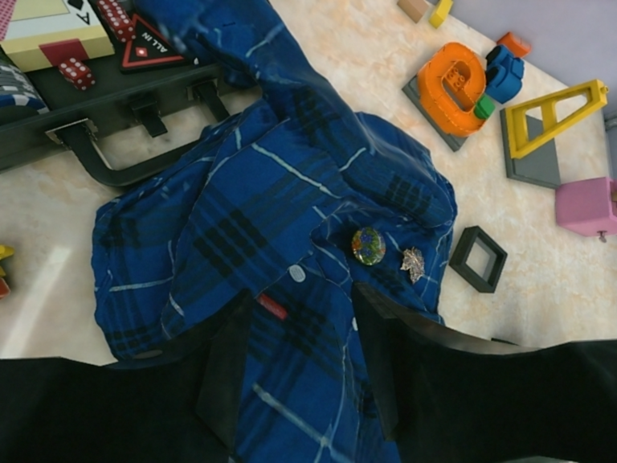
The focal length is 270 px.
### Camera-to-pink metronome near x=575, y=214 range (cm)? Leave out the unit.
46.3

### Camera-to-yellow toy near x=520, y=136 range (cm)? Leave out the unit.
44.3

### Camera-to-spot at x=27, y=346 range (cm)? Leave out the unit.
21.0

### Camera-to-grey building plate near x=521, y=169 range (cm)? Leave out the unit.
45.0

### Camera-to-spot at x=600, y=96 range (cm)? Leave out the unit.
35.2

### Camera-to-spot at x=120, y=76 range (cm)? Leave out the unit.
23.3

